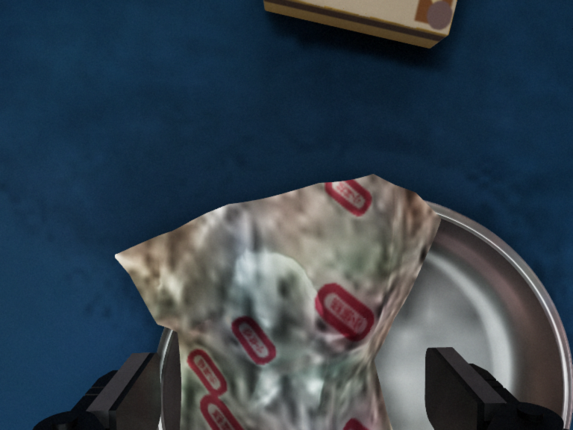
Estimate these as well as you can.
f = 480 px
Checking: how far is the snack bag located at x=257, y=344 from my camera right now?
Options: 0.279 m | 0.127 m
0.127 m
Estimate the distance from the camera to the spot at x=315, y=82.
Options: 0.160 m | 0.265 m
0.160 m
depth of the spot at x=32, y=245
Options: 0.314 m | 0.167 m | 0.089 m | 0.047 m
0.167 m
If I drew a straight line from the spot at x=31, y=176 to the snack bag located at x=257, y=344, how long would it be?
Options: 0.189 m | 0.099 m
0.099 m
What distance is there between the spot at x=522, y=277 and the spot at x=550, y=66?
Options: 0.016 m | 0.034 m | 0.071 m
0.071 m
Guess how far the spot at x=31, y=176 is from the lens.
Options: 0.086 m | 0.046 m | 0.164 m
0.164 m
distance from camera to the spot at x=204, y=426?
Options: 0.061 m | 0.218 m | 0.143 m | 0.093 m
0.143 m
Distance, the spot at x=315, y=82 to the spot at x=32, y=245?
Options: 0.064 m | 0.021 m | 0.112 m | 0.036 m
0.112 m
